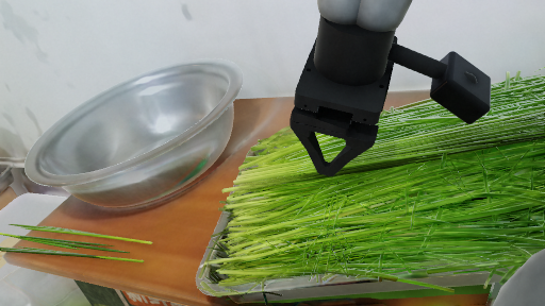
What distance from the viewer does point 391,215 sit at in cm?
50.0

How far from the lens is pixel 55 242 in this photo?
78.1cm

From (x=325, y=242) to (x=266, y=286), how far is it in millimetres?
66

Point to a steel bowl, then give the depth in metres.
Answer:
(178, 113), 0.978 metres

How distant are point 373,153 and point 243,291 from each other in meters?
0.178

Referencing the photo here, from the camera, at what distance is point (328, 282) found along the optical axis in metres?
0.487

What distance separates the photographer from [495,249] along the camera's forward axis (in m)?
0.446

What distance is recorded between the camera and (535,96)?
0.554 meters

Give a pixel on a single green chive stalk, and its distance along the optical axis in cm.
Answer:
(136, 260), 68.0 cm

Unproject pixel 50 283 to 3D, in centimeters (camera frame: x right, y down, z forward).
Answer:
(-37.8, 22.2, 95.7)

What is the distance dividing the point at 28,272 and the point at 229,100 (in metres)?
0.485

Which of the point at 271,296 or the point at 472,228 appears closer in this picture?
the point at 472,228

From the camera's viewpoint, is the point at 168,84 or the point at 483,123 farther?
the point at 168,84

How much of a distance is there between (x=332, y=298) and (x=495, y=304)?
0.443 metres

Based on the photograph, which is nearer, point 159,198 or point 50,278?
point 159,198

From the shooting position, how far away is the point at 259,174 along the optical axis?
1.951ft

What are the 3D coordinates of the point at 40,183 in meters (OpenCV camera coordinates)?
(-0.303, 0.040, 0.736)

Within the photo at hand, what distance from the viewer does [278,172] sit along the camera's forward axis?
0.580 metres

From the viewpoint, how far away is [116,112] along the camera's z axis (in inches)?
38.22
